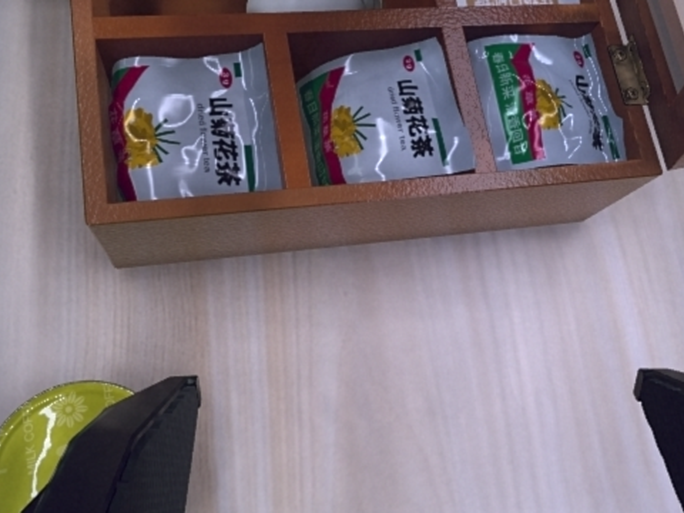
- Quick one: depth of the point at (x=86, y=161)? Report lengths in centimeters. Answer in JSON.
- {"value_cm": 18}
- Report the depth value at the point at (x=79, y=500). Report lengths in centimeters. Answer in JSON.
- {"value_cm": 6}
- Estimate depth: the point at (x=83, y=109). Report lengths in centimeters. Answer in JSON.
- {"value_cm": 19}
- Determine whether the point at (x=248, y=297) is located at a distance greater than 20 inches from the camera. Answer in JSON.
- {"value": false}
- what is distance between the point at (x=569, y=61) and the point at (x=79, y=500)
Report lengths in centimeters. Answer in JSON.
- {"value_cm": 23}
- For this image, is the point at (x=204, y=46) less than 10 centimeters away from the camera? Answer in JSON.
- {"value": false}
